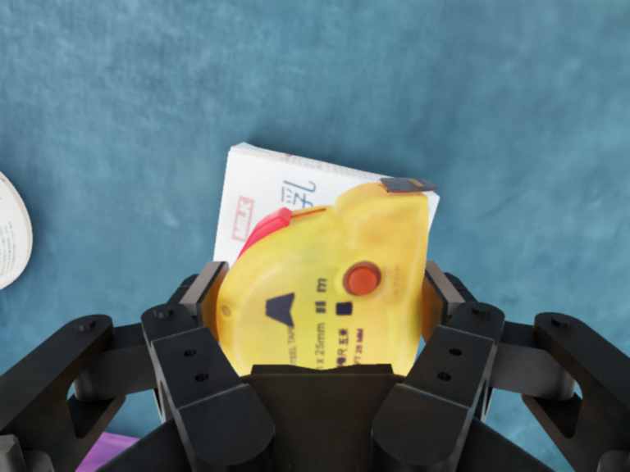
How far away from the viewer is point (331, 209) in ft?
0.43

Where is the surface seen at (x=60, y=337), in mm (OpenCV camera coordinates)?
(-62, 25, 97)

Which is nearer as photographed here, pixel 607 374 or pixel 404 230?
pixel 607 374

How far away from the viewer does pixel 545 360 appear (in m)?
0.10

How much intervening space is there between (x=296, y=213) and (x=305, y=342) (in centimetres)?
4.2

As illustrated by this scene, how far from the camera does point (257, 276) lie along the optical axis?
0.12 meters

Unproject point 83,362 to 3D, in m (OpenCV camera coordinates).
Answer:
(-0.053, 0.029, 0.091)

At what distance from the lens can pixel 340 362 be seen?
125 millimetres

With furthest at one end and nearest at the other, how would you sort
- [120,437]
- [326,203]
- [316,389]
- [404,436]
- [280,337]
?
[120,437] > [326,203] > [280,337] > [316,389] > [404,436]

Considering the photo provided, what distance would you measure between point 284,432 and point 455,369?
0.112 feet

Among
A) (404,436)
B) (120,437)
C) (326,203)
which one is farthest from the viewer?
(120,437)

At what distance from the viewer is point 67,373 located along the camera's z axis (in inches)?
3.39

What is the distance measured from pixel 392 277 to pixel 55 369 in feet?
0.28

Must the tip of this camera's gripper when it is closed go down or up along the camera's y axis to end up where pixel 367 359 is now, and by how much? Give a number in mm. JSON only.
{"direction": "down", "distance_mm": 21}

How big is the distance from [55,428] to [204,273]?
0.06 meters

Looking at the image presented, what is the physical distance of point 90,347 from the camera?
94mm

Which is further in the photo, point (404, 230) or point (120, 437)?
point (120, 437)

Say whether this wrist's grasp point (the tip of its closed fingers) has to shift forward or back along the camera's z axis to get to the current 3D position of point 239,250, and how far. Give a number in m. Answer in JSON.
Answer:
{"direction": "forward", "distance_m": 0.053}

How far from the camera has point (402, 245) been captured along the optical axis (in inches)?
4.51

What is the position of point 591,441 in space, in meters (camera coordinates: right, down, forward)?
(0.057, 0.042, 0.082)

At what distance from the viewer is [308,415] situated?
73 millimetres

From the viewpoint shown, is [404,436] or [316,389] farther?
[316,389]

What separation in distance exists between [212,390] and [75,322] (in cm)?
5.3

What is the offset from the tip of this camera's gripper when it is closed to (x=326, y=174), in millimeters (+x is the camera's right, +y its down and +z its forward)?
(3, -49, 41)

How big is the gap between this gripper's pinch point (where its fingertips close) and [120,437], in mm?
241

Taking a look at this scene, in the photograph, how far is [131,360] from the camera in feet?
0.34

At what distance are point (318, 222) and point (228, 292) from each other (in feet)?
0.12
